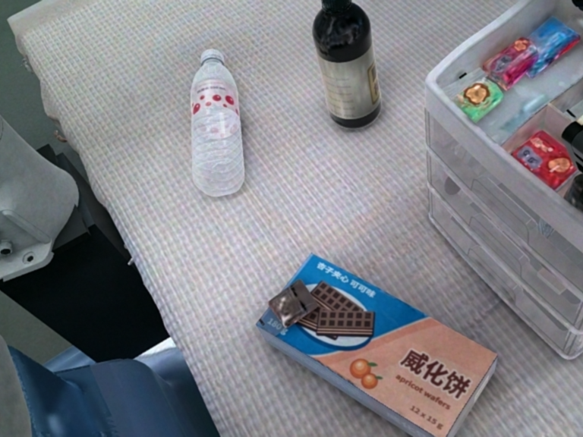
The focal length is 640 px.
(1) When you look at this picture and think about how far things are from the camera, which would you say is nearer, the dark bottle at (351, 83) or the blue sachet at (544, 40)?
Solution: the blue sachet
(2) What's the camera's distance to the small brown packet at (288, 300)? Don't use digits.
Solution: six hundred thirty-four millimetres
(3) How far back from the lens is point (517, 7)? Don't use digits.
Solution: five hundred thirty millimetres
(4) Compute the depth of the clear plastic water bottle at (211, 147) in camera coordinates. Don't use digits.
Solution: seven hundred fifty-one millimetres
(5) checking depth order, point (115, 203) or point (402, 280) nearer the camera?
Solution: point (402, 280)
